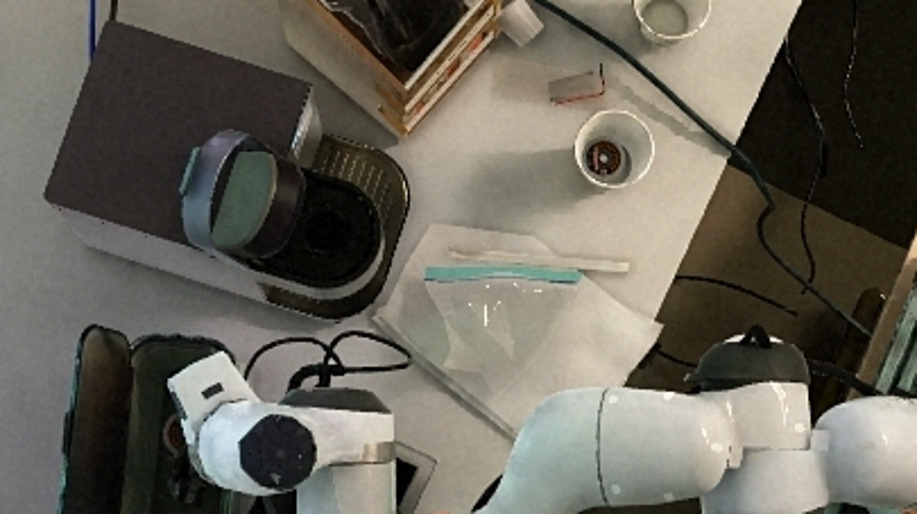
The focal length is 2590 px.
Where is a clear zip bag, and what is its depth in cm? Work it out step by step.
Pixel: (483, 338)
Endpoints: (503, 267), (503, 391)
Span in pixels = 391 - 267 = 124 px
True span: about 13.9 cm
Depth = focal length * true span / span in pixels = 2590 * 13.9 / 124 = 290.3 cm
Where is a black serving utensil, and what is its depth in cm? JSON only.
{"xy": [429, 10], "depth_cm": 268.6}
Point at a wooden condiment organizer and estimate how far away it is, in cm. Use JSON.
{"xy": [336, 30], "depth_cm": 264.9}
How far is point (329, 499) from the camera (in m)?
2.437
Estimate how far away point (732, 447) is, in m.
2.406
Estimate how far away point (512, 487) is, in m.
2.400
